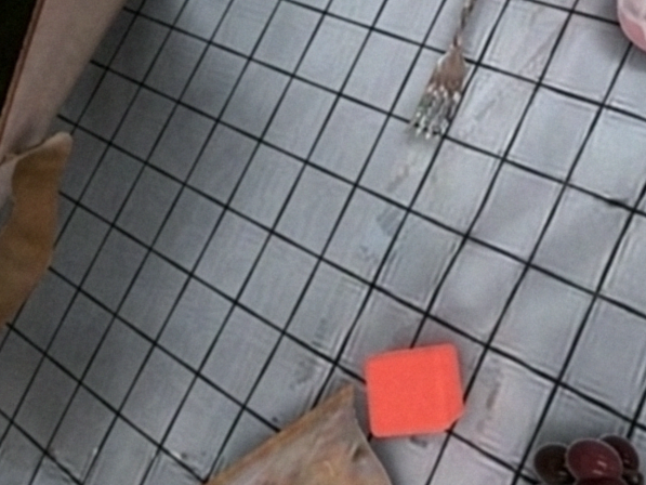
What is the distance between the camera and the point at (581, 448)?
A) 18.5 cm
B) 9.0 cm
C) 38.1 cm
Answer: A)
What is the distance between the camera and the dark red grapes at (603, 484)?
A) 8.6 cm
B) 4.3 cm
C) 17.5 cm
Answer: C)
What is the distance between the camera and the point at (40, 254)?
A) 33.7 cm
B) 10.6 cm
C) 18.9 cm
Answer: A)
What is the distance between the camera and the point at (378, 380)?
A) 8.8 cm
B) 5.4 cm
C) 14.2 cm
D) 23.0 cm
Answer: D)
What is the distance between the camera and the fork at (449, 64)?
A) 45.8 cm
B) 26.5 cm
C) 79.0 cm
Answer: B)
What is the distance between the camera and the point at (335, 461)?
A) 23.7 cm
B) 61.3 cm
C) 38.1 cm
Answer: A)
